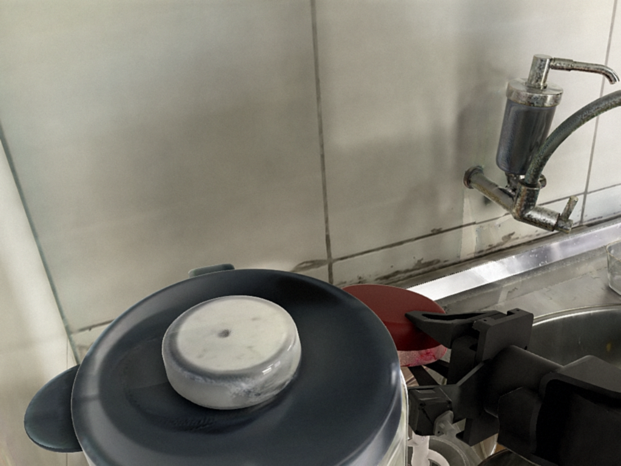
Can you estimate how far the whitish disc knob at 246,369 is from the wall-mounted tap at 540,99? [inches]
25 inches
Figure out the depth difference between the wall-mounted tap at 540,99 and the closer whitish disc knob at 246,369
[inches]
20 inches
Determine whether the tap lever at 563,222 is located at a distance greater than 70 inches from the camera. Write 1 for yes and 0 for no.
0
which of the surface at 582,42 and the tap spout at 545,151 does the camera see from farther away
the surface at 582,42
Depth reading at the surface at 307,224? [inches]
31 inches
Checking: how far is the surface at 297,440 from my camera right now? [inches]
8 inches
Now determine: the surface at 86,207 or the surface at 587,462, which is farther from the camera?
the surface at 86,207
